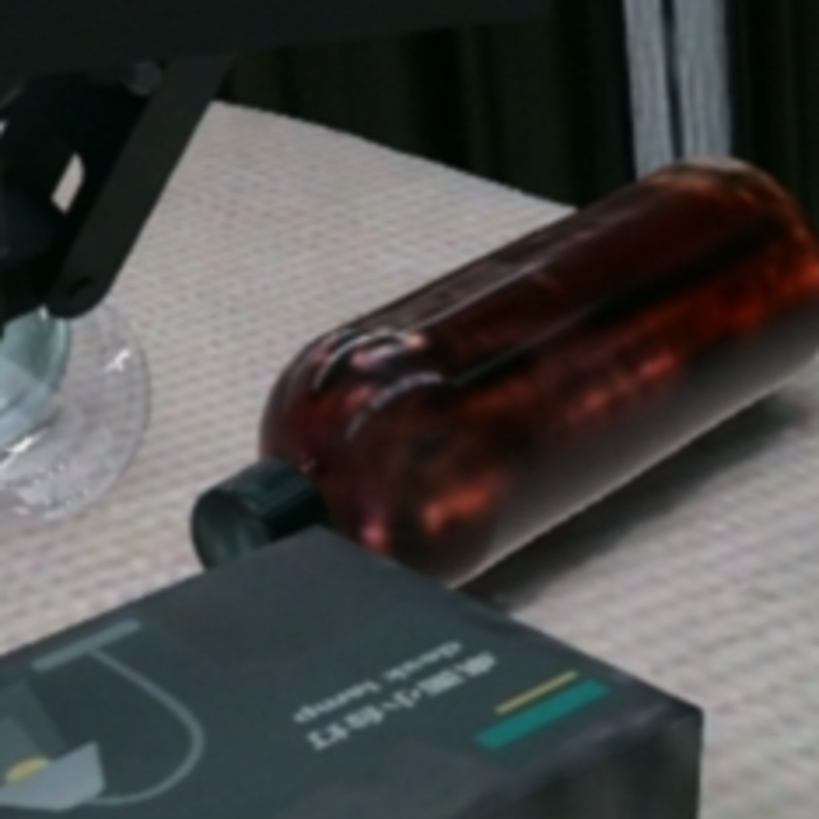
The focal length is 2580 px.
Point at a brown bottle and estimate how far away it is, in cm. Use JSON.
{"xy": [589, 302], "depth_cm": 60.3}
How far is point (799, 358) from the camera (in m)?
0.659
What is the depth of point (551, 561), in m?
0.611
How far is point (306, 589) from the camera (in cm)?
45.5
